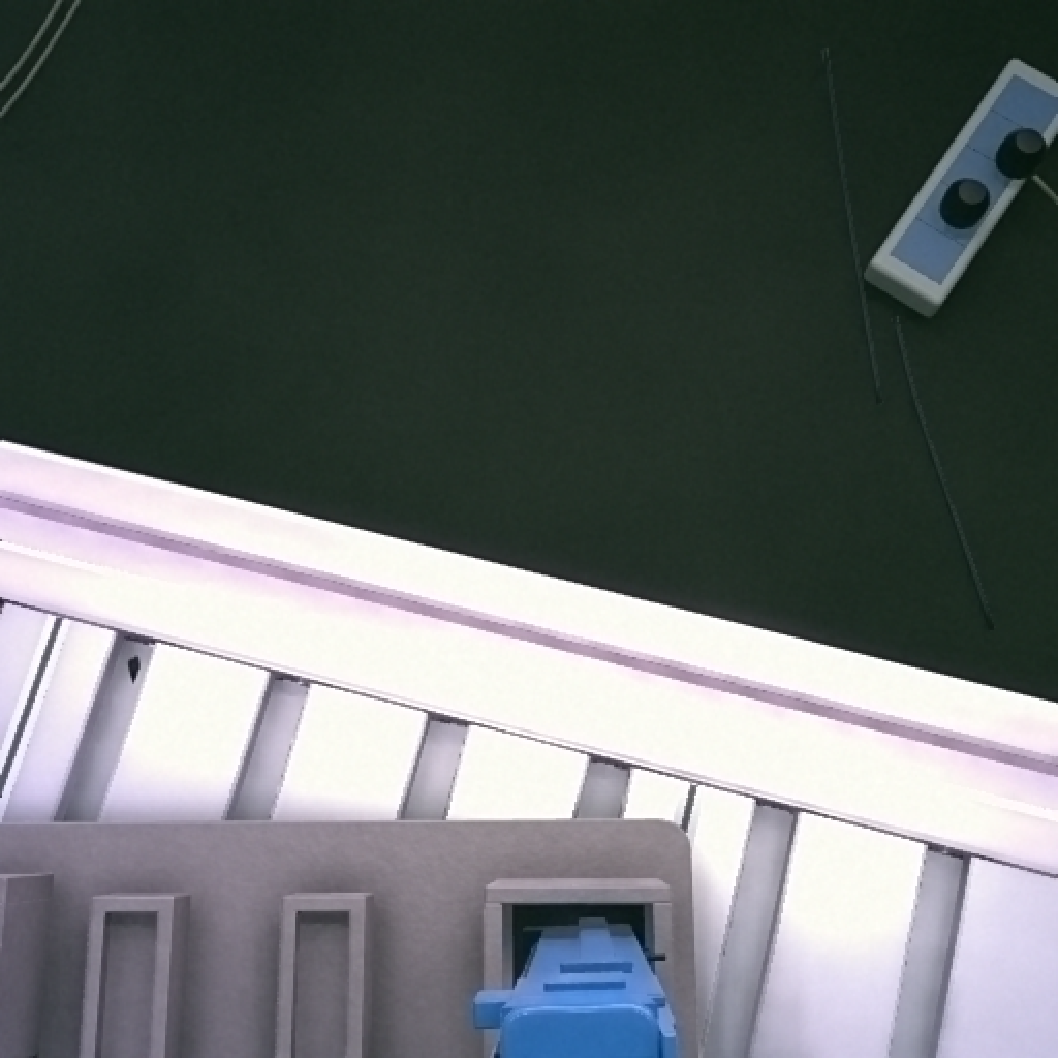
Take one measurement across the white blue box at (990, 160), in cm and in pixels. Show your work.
Real size: about 26.1 cm
Edges: (896, 297), (1049, 77)
Apparent size = sqrt((1049 - 896)^2 + (297 - 77)^2) = 268 px
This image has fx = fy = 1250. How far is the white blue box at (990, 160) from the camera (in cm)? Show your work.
Distance = focal length * real size / apparent size = 1250 * 26.1 / 268 = 121.7 cm
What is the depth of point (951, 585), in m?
1.108
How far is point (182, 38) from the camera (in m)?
1.264
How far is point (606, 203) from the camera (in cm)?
120.3
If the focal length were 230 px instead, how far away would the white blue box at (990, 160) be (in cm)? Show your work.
Distance = focal length * real size / apparent size = 230 * 26.1 / 268 = 22.4 cm
